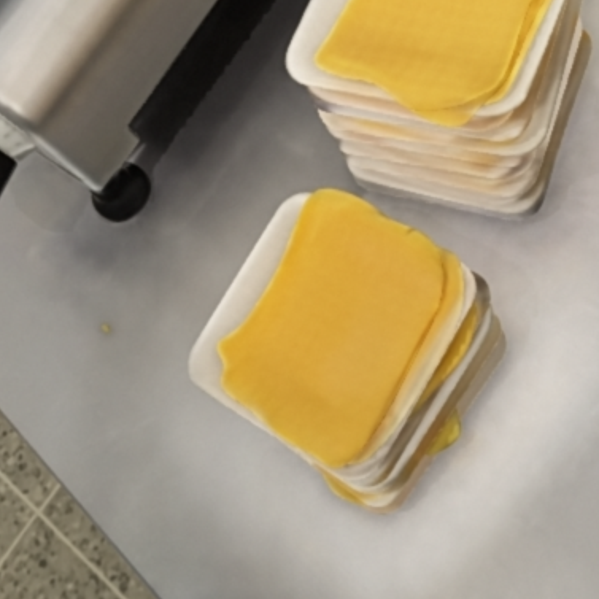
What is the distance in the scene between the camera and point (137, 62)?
0.676 m

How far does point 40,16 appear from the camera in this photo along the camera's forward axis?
0.640 meters

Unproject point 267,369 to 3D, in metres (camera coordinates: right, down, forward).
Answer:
(-0.017, 0.038, 0.585)

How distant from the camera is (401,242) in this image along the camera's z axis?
0.570 m

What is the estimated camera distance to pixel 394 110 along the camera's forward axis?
0.552m

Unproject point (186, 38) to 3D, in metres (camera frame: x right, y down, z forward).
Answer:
(-0.077, -0.176, 0.700)

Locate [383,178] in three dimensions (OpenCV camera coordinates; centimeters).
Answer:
(5.2, -7.4, 64.2)

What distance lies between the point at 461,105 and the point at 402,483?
0.208 m

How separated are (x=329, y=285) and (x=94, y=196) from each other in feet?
0.706

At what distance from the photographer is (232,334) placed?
596mm

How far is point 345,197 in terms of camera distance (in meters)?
0.592

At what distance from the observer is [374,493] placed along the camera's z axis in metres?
0.571

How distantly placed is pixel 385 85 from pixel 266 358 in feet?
0.542

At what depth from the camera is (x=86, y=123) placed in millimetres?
670

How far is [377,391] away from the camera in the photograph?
21.91 inches
